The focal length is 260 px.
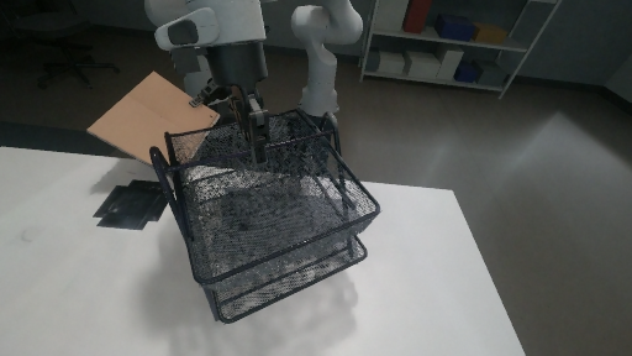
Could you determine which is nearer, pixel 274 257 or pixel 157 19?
pixel 274 257

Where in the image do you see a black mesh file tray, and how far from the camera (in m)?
[184,204], 0.362 m

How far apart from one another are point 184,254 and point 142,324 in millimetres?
138

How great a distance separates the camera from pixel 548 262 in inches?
58.74

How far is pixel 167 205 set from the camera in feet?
2.095

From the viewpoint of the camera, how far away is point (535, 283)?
1.391 m

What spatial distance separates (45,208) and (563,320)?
79.74 inches

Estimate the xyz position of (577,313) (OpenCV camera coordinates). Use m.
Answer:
(1.287, 0.666, 1.296)

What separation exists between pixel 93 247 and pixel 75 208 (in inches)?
5.40

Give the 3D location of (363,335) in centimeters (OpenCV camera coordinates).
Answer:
(8.5, 28.3, 47.3)

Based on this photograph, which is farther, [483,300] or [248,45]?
[483,300]

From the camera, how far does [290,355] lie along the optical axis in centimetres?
44.2

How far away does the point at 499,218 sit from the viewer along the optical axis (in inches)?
66.99

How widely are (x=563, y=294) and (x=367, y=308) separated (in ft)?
4.919

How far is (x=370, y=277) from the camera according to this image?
553mm

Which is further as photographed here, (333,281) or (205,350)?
(333,281)

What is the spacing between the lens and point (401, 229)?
0.649 meters

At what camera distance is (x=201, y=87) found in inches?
42.15
